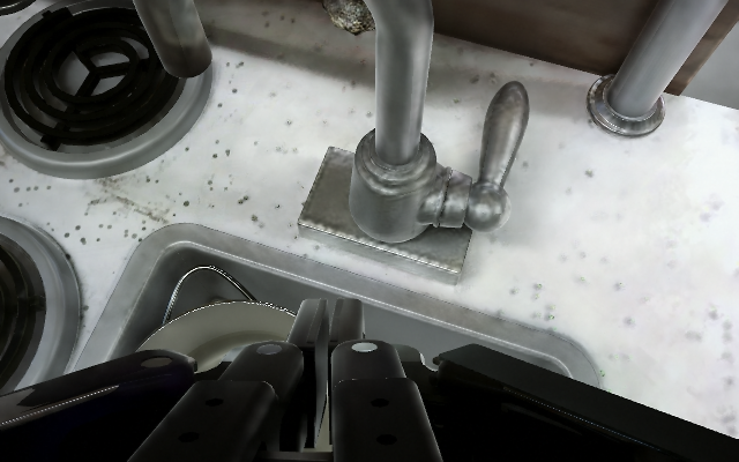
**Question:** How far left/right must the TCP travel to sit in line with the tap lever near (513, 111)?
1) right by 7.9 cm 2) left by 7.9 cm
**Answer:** 1)

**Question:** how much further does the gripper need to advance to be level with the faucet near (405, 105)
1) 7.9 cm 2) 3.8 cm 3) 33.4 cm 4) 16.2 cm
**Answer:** 1)

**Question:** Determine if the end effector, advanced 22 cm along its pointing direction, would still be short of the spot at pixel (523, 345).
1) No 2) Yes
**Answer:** 1)

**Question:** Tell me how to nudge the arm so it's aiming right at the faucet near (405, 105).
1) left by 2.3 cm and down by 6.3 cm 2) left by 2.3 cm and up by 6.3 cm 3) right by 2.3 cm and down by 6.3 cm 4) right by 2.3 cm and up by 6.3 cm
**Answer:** 4)

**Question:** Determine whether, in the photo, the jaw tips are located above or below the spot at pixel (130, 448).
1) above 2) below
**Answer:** 1)

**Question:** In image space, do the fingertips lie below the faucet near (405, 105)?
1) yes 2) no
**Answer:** 1)

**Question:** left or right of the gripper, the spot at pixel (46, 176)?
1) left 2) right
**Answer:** 1)

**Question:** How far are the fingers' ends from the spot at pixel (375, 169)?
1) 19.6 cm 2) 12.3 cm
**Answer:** 2)

